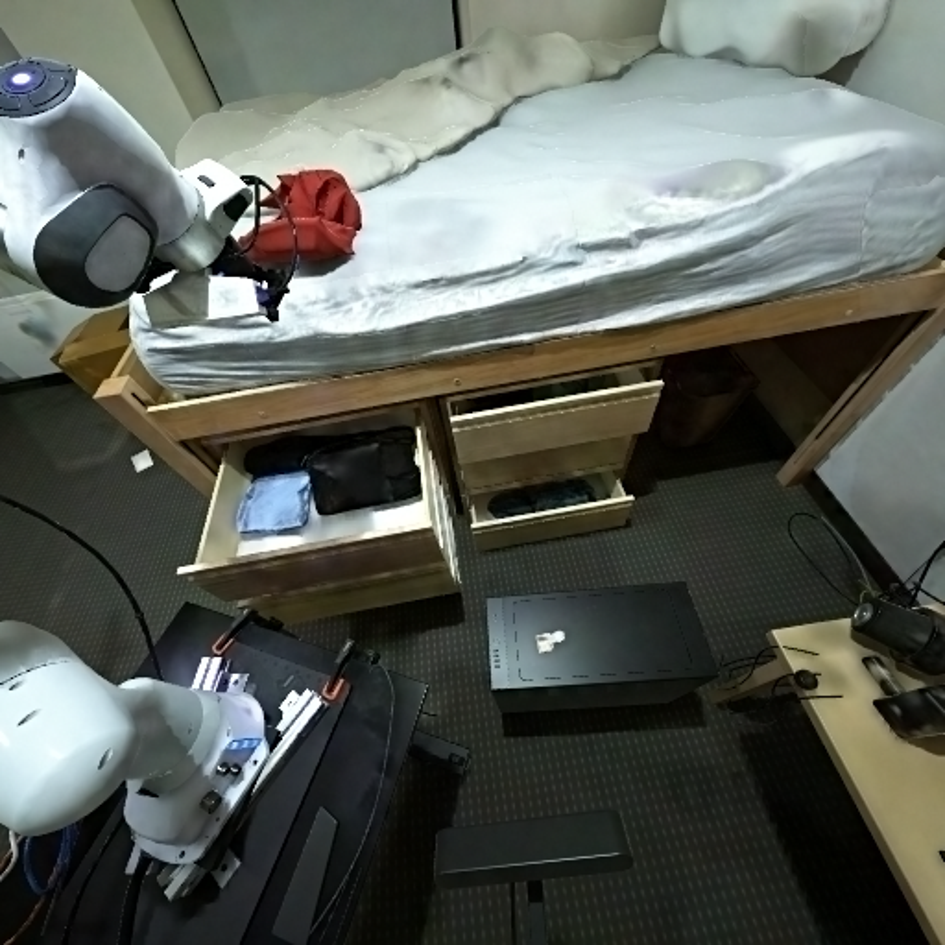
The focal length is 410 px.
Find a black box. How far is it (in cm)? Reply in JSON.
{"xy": [624, 669], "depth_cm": 99.7}
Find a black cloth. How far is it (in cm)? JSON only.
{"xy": [364, 480], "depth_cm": 119.7}
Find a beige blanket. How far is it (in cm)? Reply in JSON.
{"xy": [305, 128], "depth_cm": 117.6}
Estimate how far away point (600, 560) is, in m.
1.647
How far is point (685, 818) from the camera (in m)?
1.172
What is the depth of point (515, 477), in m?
1.547
